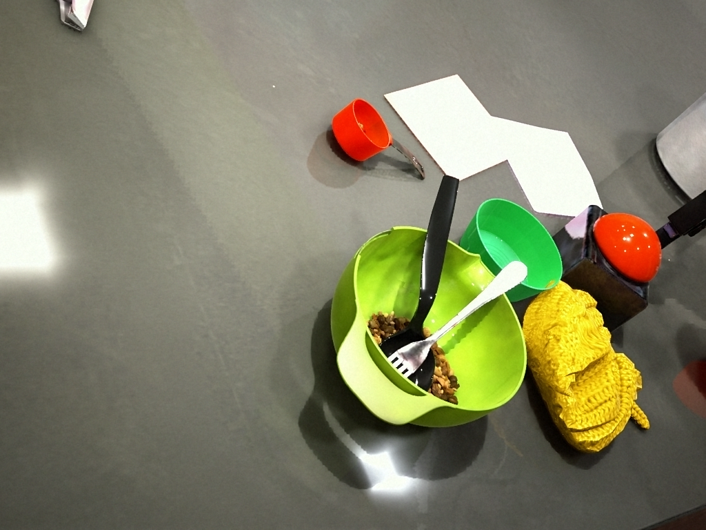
I'd like the distance from the camera to the yellow cloth at (558, 364).
About 0.978 meters.

Find the distance between the small red measuring cup at (349, 127) and the yellow cloth at (558, 364).
About 0.326 meters.

Give me the range from the camera to the small red measuring cup at (349, 127).
About 1.043 meters.

Would you say the fork at (418, 353) is behind the white napkin at (552, 168), depth-wise, from the camera's view? True or false?
False.

i need the depth for the black spoon at (440, 216)
About 0.928 meters.

